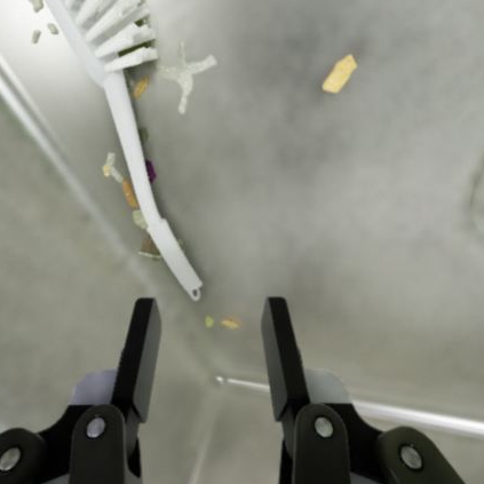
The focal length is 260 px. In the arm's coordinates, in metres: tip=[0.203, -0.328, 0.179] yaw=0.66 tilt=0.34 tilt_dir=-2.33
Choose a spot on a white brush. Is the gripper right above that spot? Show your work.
White brush: at (78, 17)
Going straight down, the gripper lands at: (261, 187)
Offset right in the picture ~ -0.090 m
Offset up in the picture ~ 0.083 m
Picture right, in the arm's axes = (cos(yaw), sin(yaw)) = (cos(0.66), sin(0.66)) = (0.790, 0.613)
Picture up, in the arm's axes = (-sin(yaw), cos(yaw)) = (-0.613, 0.790)
Move = offset right * picture right + offset up * picture up = -0.090 * (0.790, 0.613) + 0.083 * (-0.613, 0.790) = (-0.122, 0.010) m
Goal = tip + move = (0.203, -0.328) + (-0.122, 0.010) = (0.081, -0.318) m
Length of the move = sqrt((-0.122)**2 + 0.010**2) = 0.122 m
Lined up (within 0.02 m)? 0.122 >= 0.02, so no
